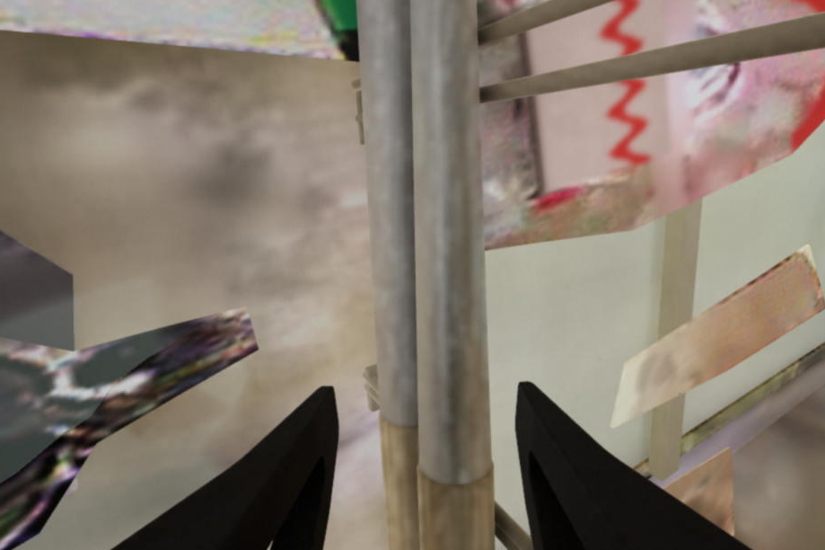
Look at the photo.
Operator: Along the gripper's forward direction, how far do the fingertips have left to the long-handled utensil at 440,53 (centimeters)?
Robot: Still 4.4 cm.
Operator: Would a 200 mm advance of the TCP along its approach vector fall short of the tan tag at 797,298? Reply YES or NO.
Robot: NO.
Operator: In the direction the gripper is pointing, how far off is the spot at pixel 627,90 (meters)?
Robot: Around 0.104 m to go.
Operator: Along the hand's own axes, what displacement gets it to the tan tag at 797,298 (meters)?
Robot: The gripper should go 0.197 m to the right, 0.052 m down and 0.127 m forward.
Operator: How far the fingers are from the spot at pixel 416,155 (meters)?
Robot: Close to 0.063 m.
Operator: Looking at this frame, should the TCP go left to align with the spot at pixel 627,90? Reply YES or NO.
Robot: NO.
